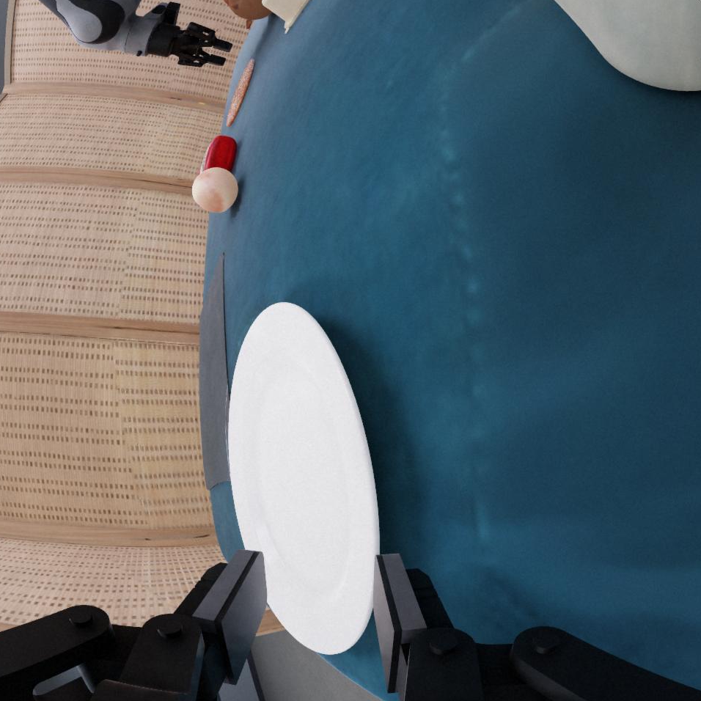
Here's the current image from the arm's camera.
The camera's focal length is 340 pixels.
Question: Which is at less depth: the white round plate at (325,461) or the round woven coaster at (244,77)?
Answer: the white round plate

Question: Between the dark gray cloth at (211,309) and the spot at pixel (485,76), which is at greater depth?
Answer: the dark gray cloth at (211,309)

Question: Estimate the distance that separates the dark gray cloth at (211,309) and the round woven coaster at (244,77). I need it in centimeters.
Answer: roughly 49.0 cm

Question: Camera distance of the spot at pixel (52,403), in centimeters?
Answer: roughly 57.7 cm

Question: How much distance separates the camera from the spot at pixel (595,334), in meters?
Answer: roughly 0.069 m

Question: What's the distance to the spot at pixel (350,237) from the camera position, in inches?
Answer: roughly 6.5 in

